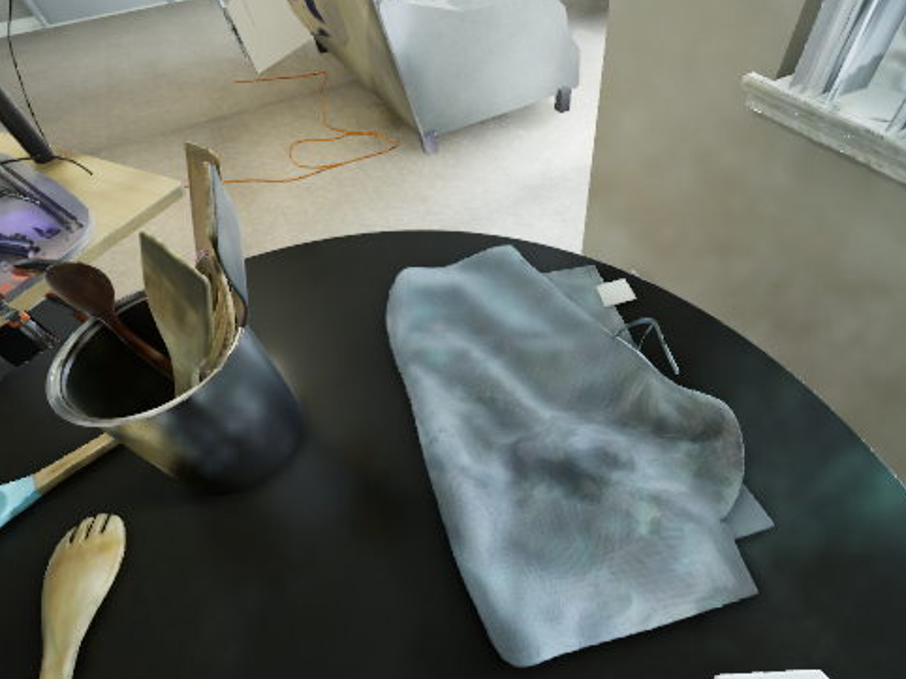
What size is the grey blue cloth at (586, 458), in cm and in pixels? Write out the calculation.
Physical size ≈ 41.5 cm
Edges: (518, 252), (644, 631)
Apparent size = √((644 − 518)² + (631 − 252)²) = 399 px
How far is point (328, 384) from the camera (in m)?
0.533
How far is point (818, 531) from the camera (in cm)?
40.7
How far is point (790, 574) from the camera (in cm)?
38.7
